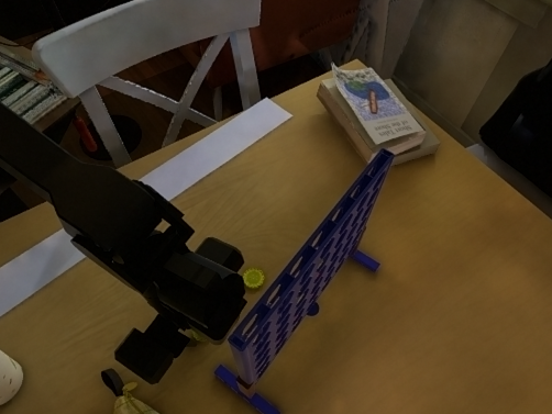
Depth reading at the white strip at (x=51, y=255), in inches? Roughly is fine. Say it as you would aloud.
twenty-four inches
Depth reading at the blue board at (x=362, y=203), in inches? Roughly is fine. Say it as you would aloud.
seventeen inches
Depth reading at the white chair at (x=102, y=51), in inches? Roughly is fine. Say it as you would aloud.
twenty-eight inches
